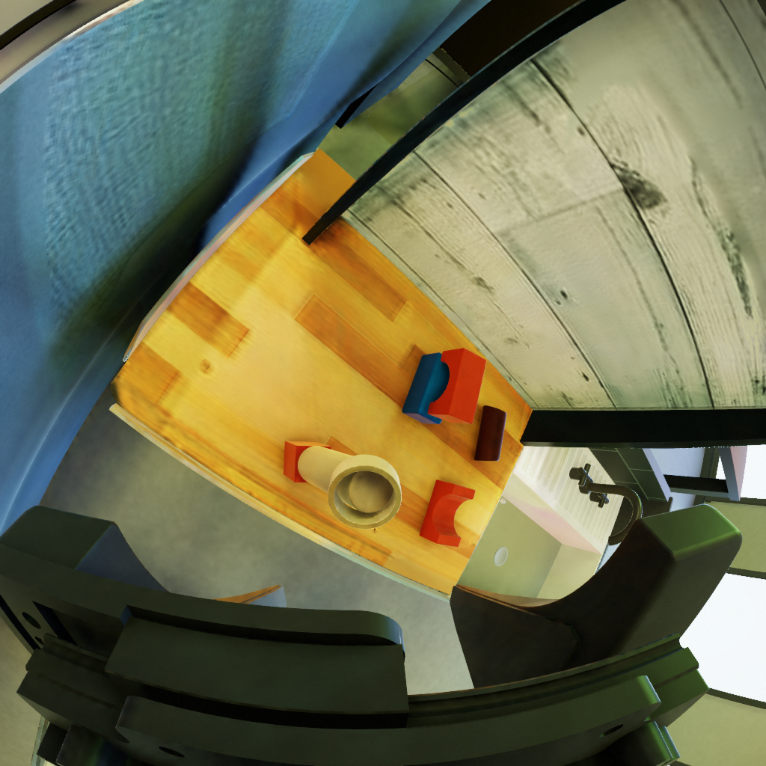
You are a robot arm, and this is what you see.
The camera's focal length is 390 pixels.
**Question:** Determine the physical width of the ring.
**Answer:** Somewhere near 3.8 cm.

**Question:** Estimate the camera's range to the brown cylinder at (488, 446).
**Answer:** Approximately 38.9 cm.

**Question:** Which object, the red block at (461, 401) or the ring, has more distance to the camera?
**Answer:** Probably the red block.

**Question:** From this vantage point, how far off is the red cube?
**Answer:** Around 28.4 cm.

